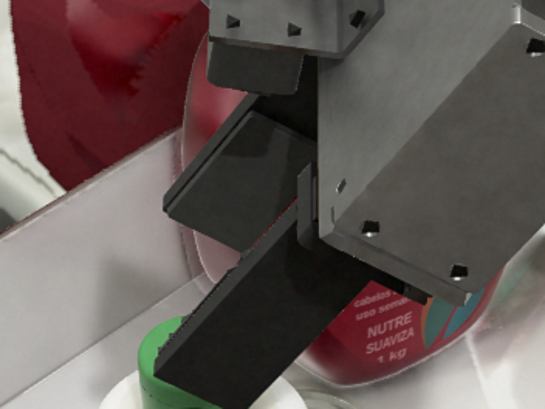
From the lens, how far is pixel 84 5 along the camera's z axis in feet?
3.554

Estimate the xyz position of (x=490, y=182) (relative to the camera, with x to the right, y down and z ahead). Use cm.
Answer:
(5.3, -0.5, 73.4)

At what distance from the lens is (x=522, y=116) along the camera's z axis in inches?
28.34

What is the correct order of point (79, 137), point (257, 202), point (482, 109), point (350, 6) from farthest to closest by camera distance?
point (79, 137) > point (257, 202) > point (350, 6) > point (482, 109)

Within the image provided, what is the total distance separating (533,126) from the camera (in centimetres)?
72.2

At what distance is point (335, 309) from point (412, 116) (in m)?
0.094

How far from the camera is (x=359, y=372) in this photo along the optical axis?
1.159 metres

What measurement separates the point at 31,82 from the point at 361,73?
0.333m

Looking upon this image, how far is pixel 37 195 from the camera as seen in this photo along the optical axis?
43.98 inches

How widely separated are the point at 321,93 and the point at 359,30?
21mm

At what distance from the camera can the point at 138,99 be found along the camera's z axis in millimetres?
1132

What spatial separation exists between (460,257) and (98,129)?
0.391m

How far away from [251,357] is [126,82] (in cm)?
31.7

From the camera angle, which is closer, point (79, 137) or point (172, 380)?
point (172, 380)

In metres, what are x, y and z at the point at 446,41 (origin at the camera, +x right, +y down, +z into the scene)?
(0.042, -0.039, 0.730)

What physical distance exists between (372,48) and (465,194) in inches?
2.14

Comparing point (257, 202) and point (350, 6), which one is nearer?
point (350, 6)

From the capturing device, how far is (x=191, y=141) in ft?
3.692

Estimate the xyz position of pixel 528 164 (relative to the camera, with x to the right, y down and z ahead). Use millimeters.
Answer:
(62, -10, 730)

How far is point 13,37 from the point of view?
1065 mm

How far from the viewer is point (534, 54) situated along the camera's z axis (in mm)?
708

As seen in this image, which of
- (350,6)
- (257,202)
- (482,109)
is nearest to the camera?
(482,109)
